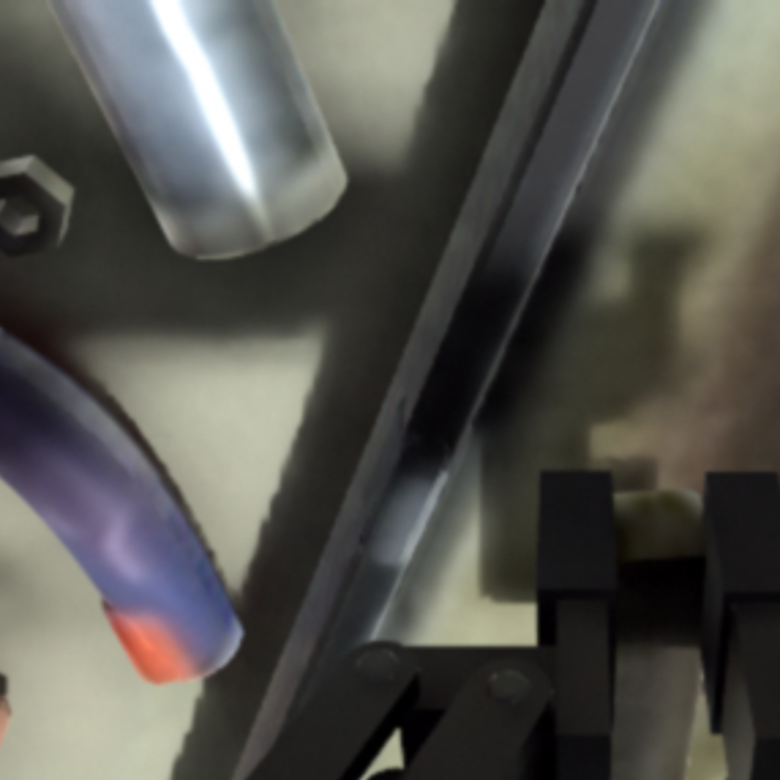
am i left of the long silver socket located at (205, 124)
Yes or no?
No.

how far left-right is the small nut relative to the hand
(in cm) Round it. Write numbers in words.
Seven centimetres left.

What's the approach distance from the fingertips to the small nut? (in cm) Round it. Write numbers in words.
Three centimetres.

